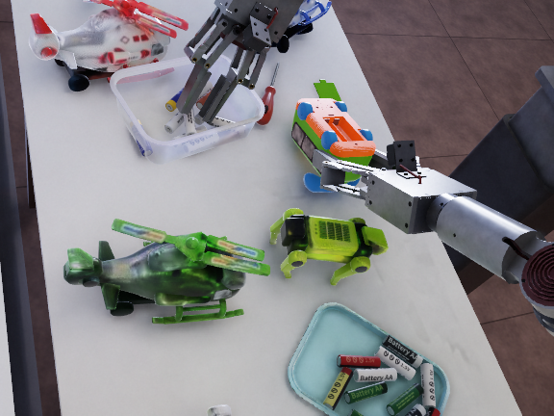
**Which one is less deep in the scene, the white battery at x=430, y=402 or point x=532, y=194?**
white battery at x=430, y=402

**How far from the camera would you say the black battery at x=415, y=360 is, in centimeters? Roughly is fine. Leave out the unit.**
70

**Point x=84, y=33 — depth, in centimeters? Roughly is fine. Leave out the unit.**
74

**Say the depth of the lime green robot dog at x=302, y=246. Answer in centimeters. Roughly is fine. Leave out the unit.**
67

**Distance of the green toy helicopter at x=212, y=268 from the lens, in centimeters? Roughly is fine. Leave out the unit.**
60

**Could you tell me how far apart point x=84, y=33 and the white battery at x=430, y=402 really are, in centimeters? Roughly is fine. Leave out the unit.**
60

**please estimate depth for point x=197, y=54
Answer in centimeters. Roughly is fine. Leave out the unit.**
71

